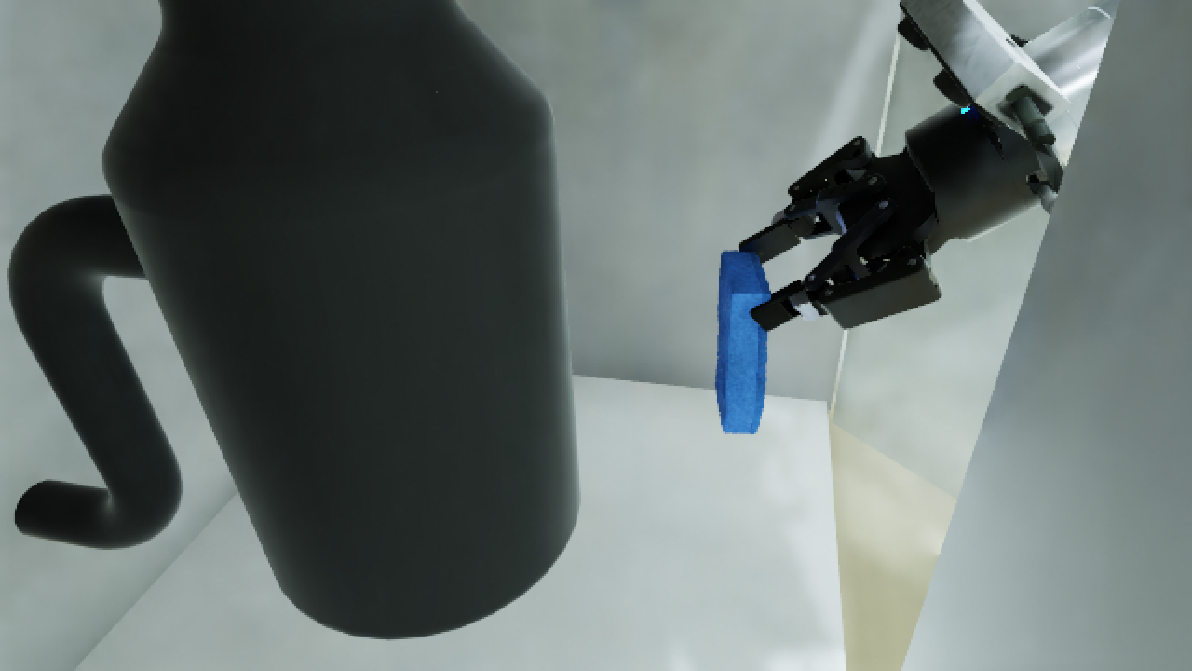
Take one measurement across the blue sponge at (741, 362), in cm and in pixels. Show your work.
True size ~ 12.4 cm
Opposite edges: (738, 433), (746, 253)
Apparent size = sqrt((746 - 738)**2 + (433 - 253)**2) = 180 px
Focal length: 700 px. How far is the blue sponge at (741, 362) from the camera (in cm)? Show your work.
Distance from the camera = focal length * true size / apparent size = 700 * 12.4 / 180 = 48.2 cm
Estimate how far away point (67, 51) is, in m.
0.490
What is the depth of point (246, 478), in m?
0.287
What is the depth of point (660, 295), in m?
0.760
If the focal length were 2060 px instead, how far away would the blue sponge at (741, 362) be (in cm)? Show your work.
Distance from the camera = focal length * true size / apparent size = 2060 * 12.4 / 180 = 141.9 cm
